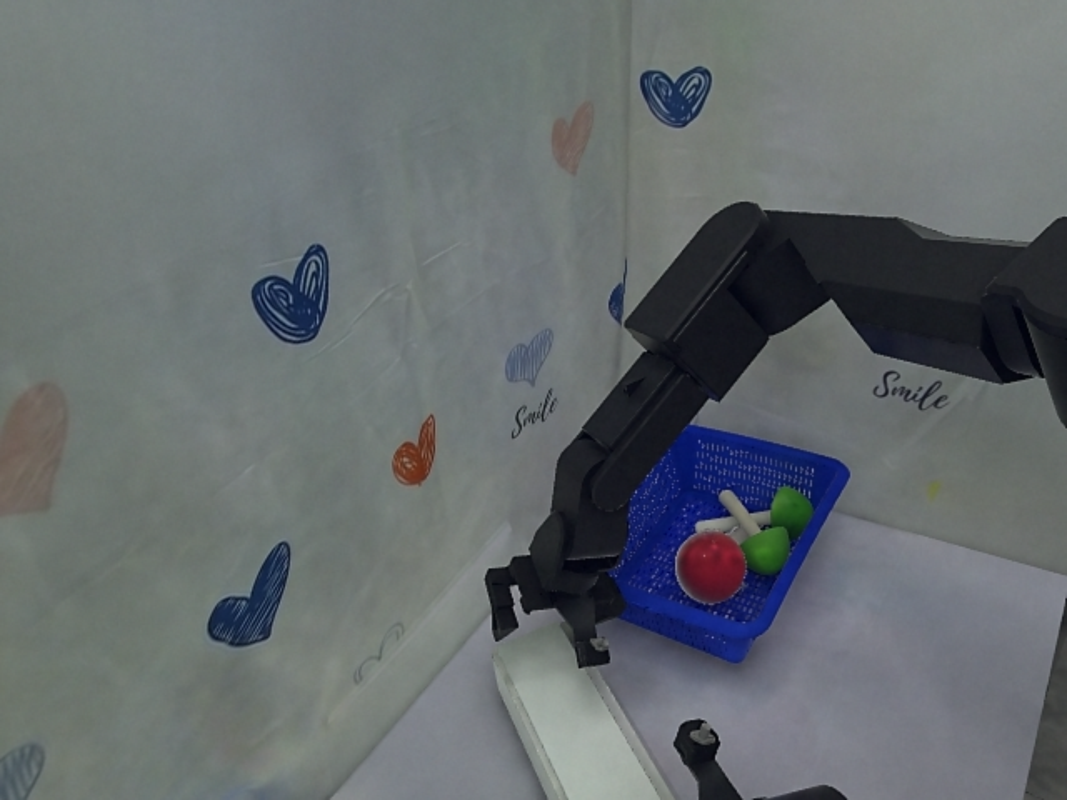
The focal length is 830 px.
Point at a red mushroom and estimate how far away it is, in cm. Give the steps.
Pixel: (716, 552)
Opposite edges: (711, 528), (711, 602)
Apparent span = 602 − 528 = 74 px
Real span ≈ 9.1 cm
Depth = focal length × real span ÷ apparent span = 830 × 9.1 ÷ 74 = 102.1 cm
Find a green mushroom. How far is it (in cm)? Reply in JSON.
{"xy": [771, 550], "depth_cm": 103.7}
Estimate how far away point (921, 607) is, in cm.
101.3
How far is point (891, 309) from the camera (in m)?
0.621
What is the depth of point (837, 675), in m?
0.942
